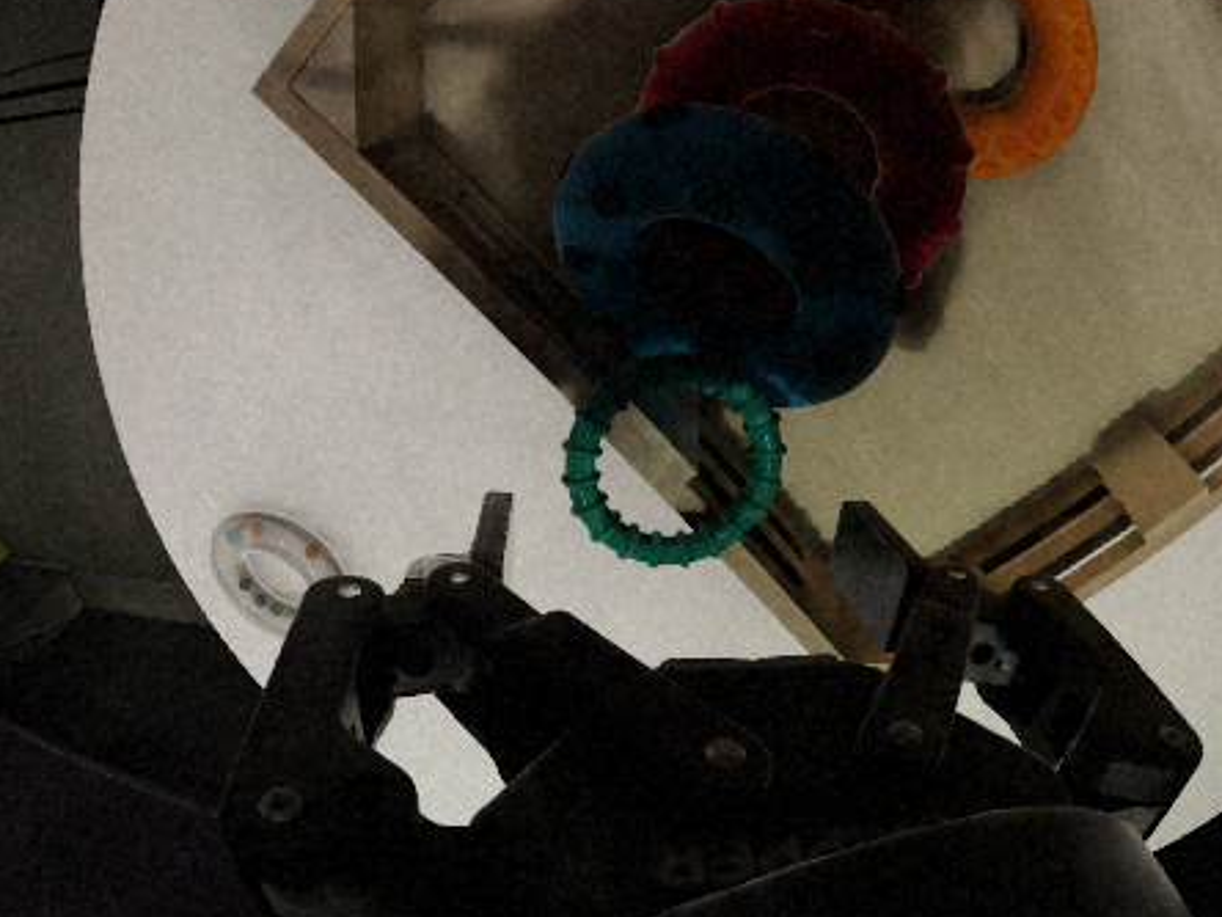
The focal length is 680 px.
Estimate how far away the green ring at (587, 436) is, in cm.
18.5
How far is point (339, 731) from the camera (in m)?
0.079
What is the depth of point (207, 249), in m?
0.250
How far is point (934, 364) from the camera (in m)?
0.203
